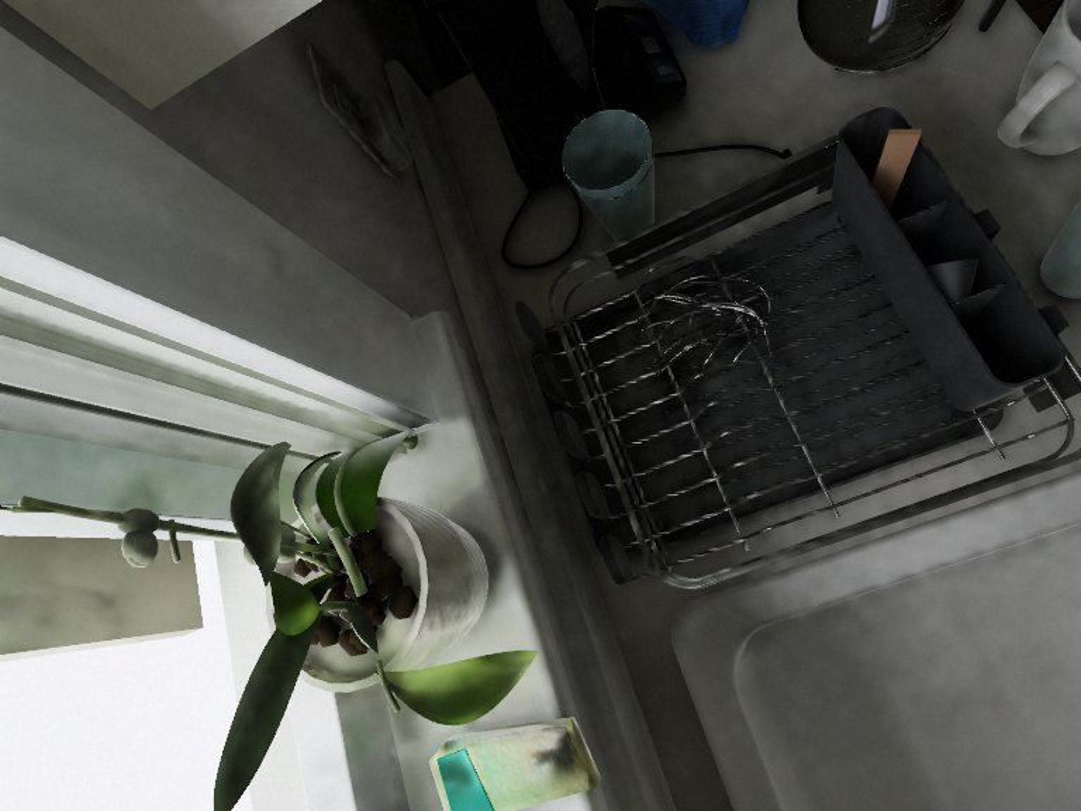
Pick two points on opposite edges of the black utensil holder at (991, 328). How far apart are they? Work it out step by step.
Actual size ~ 26.0 cm
Edge pixels: (860, 115), (1024, 386)
Size in the image = sqrt((1024 - 860)**2 + (386 - 115)**2) = 317 px
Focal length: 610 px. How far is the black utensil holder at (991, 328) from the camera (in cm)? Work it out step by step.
Distance = focal length * actual size / size in the image = 610 * 26.0 / 317 = 50.0 cm
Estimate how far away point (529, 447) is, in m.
0.63
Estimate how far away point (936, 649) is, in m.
0.70
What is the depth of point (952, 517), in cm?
55.0
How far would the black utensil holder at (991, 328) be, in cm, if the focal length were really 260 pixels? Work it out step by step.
Distance = focal length * actual size / size in the image = 260 * 26.0 / 317 = 21.3 cm
